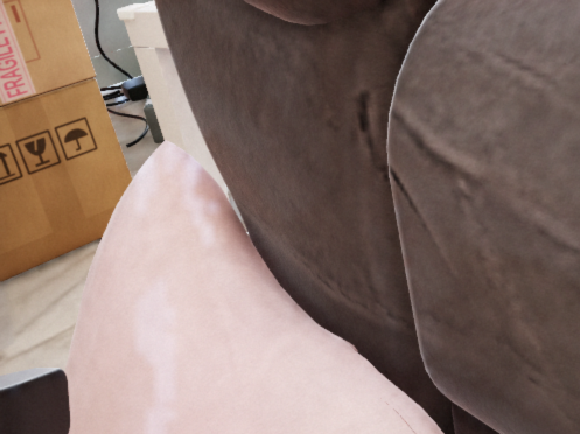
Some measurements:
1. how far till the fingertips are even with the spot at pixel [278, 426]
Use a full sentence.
Along the tool axis, the spot at pixel [278, 426] sits beyond the tool tip by 189 millimetres.
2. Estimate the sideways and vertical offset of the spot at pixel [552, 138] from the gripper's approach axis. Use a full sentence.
In the gripper's frame, pointing the fingers straight at the spot at pixel [552, 138] calls for a shift of 64 millimetres to the right and 38 millimetres up.
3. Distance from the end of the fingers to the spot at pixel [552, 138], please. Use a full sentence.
The spot at pixel [552, 138] is located 152 millimetres from the end effector's fingertips.
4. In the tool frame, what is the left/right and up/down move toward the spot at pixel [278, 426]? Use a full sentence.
To line the gripper up with the spot at pixel [278, 426], it should move 40 millimetres to the left and 93 millimetres down.
